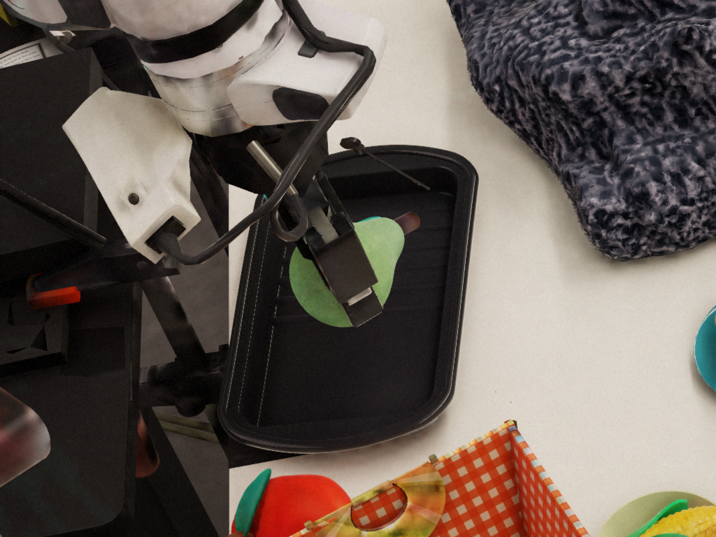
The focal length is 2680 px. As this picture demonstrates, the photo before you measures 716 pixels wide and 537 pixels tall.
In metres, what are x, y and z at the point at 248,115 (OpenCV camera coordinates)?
(-0.060, -0.084, 1.473)

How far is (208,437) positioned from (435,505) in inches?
49.66

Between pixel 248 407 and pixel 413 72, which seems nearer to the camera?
pixel 248 407

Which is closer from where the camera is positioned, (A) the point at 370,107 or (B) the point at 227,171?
(B) the point at 227,171

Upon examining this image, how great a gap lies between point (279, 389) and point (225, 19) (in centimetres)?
35.9

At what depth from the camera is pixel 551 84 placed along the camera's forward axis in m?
1.710

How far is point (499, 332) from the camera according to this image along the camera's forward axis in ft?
5.611

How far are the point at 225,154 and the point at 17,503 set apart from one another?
31.3 centimetres

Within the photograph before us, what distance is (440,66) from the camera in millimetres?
1893

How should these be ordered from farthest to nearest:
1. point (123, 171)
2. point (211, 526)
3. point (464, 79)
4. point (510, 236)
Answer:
point (211, 526)
point (464, 79)
point (510, 236)
point (123, 171)

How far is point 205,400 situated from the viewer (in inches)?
73.16

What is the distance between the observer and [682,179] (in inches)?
66.24

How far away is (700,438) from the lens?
161.0cm

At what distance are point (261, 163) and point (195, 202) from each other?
1.565 metres

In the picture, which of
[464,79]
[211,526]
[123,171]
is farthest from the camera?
[211,526]

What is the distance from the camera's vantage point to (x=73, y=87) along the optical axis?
6.119ft

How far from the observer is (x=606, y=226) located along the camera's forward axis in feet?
5.553

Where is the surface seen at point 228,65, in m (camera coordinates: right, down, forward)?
(-0.070, -0.110, 1.451)

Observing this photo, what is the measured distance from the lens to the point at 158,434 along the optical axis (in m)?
2.097

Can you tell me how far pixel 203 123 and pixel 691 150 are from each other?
35.9cm

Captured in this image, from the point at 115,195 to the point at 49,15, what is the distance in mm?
105

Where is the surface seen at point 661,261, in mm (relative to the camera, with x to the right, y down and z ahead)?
(194, -5, 1713)
